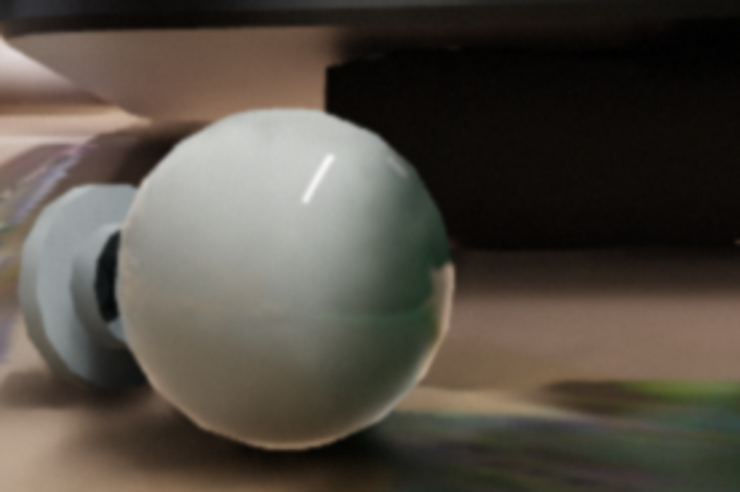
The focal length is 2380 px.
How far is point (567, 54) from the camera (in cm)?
23.9
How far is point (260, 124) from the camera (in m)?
0.184
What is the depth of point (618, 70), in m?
0.239
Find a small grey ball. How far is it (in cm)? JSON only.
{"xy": [295, 314], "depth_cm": 17.6}
